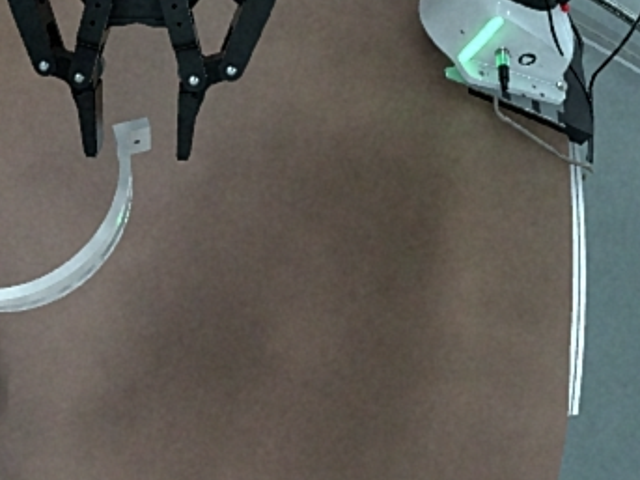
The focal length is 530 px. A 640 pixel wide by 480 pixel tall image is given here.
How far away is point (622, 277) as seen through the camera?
1.598 m

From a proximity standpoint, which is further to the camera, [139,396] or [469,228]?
[469,228]

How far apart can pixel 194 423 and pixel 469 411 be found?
253mm

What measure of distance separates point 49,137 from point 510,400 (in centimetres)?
51.8

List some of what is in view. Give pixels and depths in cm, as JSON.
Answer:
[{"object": "white semicircular bracket", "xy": [135, 142], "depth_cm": 30.9}]

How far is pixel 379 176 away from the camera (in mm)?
534

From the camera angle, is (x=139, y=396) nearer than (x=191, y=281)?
Yes

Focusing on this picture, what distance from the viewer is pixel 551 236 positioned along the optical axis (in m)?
0.574

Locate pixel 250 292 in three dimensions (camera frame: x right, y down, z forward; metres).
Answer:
(-0.059, 0.046, 0.457)

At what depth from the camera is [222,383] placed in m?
0.424

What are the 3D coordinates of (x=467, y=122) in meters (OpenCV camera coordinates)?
(0.175, -0.132, 0.594)

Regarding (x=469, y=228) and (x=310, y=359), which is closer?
(x=310, y=359)

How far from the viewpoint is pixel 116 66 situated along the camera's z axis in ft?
1.619

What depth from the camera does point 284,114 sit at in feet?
1.730

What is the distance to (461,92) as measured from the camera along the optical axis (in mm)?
609

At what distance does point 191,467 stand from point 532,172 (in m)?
0.483

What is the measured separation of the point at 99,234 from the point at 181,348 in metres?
0.181

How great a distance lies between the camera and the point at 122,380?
1.314 feet
